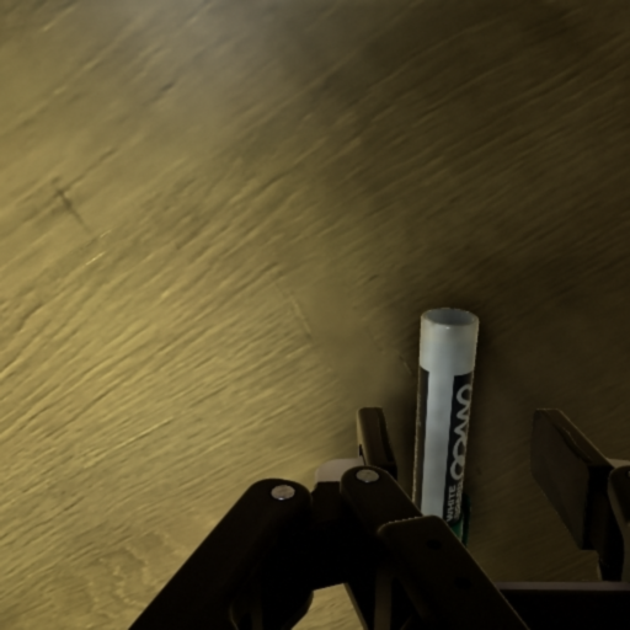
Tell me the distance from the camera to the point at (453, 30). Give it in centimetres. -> About 15.6cm.
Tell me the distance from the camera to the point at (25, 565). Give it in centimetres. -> About 22.9cm.
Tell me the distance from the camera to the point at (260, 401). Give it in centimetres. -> About 19.9cm.
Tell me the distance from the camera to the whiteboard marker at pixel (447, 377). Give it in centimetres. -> About 17.4cm.
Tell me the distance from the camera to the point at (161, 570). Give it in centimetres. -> About 22.8cm.
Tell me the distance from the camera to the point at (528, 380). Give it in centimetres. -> About 19.3cm.
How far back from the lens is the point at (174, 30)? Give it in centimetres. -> It's roughly 15.8cm from the lens.
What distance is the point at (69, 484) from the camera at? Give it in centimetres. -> About 21.4cm.
